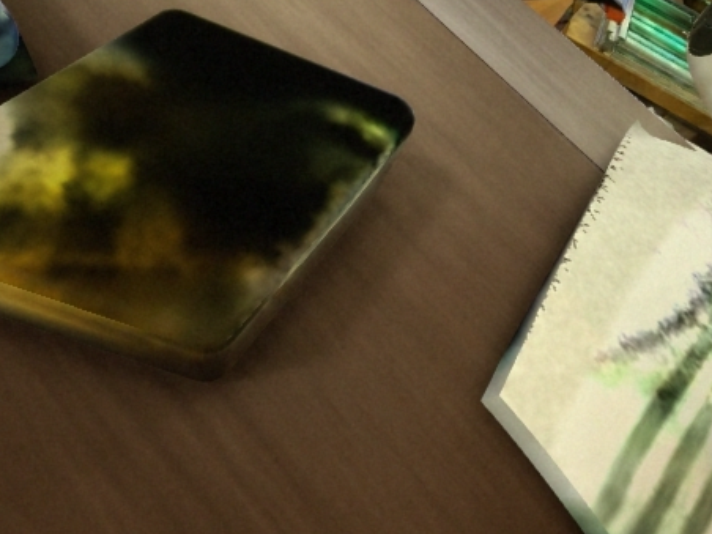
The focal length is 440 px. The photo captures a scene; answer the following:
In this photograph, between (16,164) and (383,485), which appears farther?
(383,485)

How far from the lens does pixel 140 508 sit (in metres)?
0.102

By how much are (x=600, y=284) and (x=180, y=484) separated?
157mm

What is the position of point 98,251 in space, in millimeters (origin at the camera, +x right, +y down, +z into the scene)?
(-55, -3, 88)

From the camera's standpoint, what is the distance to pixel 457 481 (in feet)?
0.428

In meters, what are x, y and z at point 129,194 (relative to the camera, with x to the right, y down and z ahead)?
(-0.052, -0.016, 0.095)

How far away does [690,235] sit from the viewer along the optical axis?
19.8cm

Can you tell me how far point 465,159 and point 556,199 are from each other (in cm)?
4.3

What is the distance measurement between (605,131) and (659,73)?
0.883 m

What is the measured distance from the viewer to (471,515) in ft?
0.417

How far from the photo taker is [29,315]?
9.8 centimetres

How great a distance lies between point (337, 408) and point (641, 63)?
1056mm

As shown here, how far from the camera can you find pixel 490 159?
7.75 inches

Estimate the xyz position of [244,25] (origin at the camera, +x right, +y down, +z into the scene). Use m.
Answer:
(-0.049, -0.103, 0.189)

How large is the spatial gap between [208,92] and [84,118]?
0.031 m

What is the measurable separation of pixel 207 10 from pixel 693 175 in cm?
23.4

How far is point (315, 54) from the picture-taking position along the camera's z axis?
19.4cm

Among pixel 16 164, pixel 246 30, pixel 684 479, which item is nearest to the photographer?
pixel 16 164

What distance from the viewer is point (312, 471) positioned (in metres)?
0.119

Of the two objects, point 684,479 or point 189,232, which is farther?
point 684,479

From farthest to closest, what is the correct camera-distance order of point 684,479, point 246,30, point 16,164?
point 246,30 → point 684,479 → point 16,164

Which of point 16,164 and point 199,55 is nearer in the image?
point 16,164

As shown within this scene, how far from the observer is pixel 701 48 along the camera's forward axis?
37.9cm
